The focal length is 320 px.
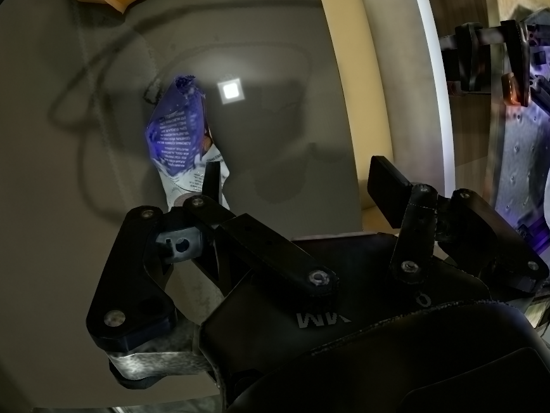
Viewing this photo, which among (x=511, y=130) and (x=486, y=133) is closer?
(x=511, y=130)

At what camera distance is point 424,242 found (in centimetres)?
8.8

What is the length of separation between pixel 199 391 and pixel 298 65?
35.0cm

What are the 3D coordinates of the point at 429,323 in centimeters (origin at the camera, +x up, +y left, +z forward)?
(-1.7, -2.3, 4.1)

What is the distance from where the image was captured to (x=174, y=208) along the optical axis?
0.12m

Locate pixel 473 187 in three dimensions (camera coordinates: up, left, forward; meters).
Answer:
(0.081, -1.044, 1.458)

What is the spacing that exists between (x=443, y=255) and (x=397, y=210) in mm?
1676

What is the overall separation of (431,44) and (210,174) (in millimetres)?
306

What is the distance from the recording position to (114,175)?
0.744 feet

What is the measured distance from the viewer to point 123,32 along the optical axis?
0.19 metres

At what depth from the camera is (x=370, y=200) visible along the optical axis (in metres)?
0.48

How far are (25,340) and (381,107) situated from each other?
1.812 ft

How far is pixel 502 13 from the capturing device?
0.870 feet

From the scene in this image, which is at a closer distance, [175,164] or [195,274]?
[175,164]

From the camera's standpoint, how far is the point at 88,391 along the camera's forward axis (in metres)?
0.29

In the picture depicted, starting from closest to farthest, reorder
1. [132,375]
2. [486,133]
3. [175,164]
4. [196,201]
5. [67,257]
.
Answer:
[132,375] → [196,201] → [175,164] → [67,257] → [486,133]

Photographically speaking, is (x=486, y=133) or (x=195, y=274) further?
(x=486, y=133)

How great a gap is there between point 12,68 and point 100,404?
385 millimetres

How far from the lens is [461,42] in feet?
1.09

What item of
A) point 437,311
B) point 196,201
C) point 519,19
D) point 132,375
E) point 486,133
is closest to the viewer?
point 437,311

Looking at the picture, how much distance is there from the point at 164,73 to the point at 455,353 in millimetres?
236

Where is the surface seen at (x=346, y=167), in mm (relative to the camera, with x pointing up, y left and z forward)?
(33, -61, 266)

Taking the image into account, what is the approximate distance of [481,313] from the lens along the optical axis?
4.1 cm
